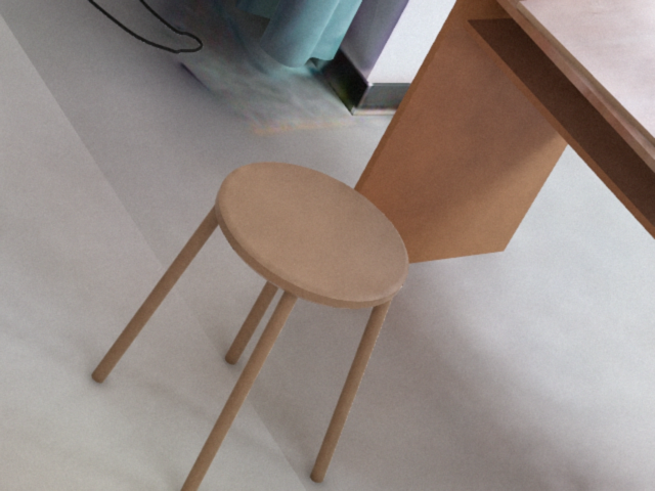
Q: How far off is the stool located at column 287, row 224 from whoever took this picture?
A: 3.76m.
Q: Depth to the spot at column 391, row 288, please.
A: 3.75m.
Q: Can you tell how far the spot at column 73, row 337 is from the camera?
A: 4.07m.
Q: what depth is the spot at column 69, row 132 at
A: 4.52m.
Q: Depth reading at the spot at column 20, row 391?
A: 3.92m.
